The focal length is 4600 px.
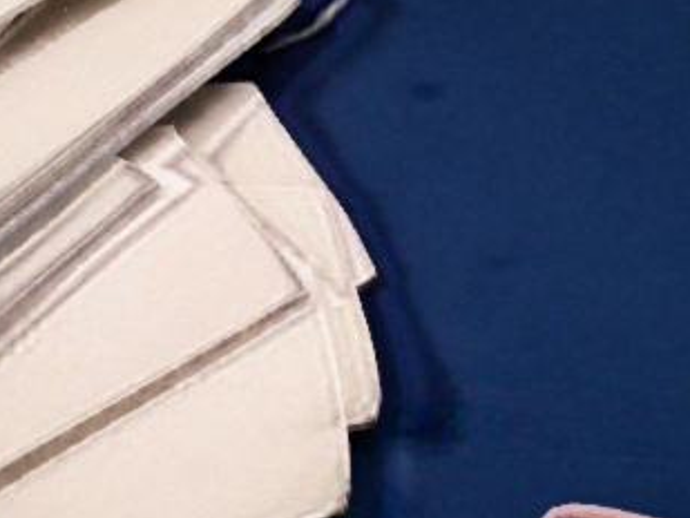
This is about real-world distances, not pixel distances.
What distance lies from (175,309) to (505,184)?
0.05 m

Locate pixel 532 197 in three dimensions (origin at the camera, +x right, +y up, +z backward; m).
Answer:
(0.025, 0.008, -0.611)

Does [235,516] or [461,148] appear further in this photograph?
[461,148]

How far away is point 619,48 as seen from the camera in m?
0.63

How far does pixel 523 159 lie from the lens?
617 mm

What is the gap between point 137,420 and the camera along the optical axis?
58.4 centimetres

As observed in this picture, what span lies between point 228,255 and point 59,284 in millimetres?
23

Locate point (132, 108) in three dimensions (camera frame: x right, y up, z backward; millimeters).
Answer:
(-29, 20, -621)

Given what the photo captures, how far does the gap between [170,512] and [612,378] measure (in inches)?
2.33

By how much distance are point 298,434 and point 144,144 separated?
6.4cm

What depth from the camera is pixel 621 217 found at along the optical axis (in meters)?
0.60

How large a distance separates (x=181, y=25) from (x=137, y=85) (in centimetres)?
1.5

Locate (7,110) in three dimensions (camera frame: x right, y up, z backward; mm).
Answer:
(-46, 20, -625)

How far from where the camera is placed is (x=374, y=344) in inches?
23.46

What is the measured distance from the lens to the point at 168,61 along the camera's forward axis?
0.63 m

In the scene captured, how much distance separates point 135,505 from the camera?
57.4cm

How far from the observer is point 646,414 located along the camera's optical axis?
0.58 meters

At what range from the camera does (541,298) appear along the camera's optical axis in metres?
0.60

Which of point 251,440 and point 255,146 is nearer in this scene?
point 251,440

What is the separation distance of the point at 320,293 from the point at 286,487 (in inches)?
1.44
